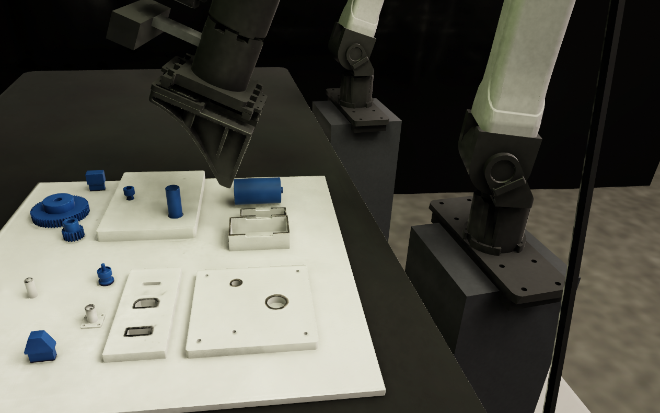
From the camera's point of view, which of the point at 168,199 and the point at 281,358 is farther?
the point at 168,199

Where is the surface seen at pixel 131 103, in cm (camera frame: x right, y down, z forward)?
(-38.4, -19.9, 99.2)

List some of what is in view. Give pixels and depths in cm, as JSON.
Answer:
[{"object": "thick blue cylinder", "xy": [255, 192], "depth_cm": 63.5}, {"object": "large blue round gear", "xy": [71, 208], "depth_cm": 60.5}, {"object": "blue upright peg", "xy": [174, 205], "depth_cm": 58.3}, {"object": "blue block", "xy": [37, 347], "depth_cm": 40.6}]

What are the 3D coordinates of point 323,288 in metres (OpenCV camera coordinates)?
(-0.006, 0.082, 0.512)

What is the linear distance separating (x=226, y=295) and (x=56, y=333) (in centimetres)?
14.6

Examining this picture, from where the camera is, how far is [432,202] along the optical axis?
0.66 meters

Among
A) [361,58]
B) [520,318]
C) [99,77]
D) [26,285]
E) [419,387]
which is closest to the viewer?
[419,387]

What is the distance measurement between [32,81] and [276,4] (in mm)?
853

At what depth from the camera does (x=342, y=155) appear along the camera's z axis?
0.98 m

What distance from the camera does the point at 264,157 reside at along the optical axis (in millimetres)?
799

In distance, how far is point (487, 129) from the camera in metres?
0.49

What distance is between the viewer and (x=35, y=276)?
51.0 centimetres

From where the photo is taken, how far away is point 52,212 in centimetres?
59.3

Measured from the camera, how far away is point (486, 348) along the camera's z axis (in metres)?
0.57

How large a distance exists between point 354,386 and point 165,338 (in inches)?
6.40

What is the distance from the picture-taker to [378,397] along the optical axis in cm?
40.6

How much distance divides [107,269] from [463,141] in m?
0.39

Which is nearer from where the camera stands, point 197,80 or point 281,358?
point 281,358
